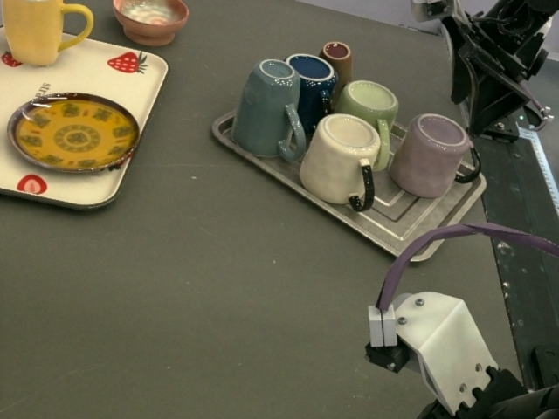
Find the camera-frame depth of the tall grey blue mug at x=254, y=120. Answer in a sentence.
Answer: The tall grey blue mug at x=254, y=120 sits 800 mm from the camera.
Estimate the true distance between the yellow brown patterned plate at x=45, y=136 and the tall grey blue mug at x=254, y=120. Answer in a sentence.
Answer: As the crow flies, the yellow brown patterned plate at x=45, y=136 to the tall grey blue mug at x=254, y=120 is 261 mm.
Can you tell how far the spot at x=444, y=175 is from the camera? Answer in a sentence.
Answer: The camera sees the spot at x=444, y=175 at a depth of 822 mm.
